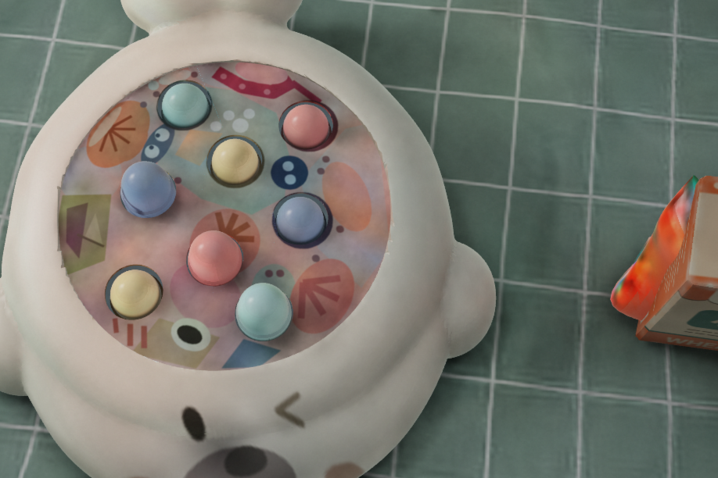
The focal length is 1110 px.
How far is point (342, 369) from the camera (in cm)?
44.7
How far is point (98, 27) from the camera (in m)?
0.558
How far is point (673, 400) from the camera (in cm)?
48.6
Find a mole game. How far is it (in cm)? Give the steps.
Pixel: (240, 241)
Opposite edges: (64, 452), (368, 72)
Apparent span = √((368 − 64)² + (452 − 72)²) = 487 px
Actual span ≈ 20.7 cm
Distance = focal length × actual span / apparent span = 1110 × 20.7 / 487 = 47.2 cm
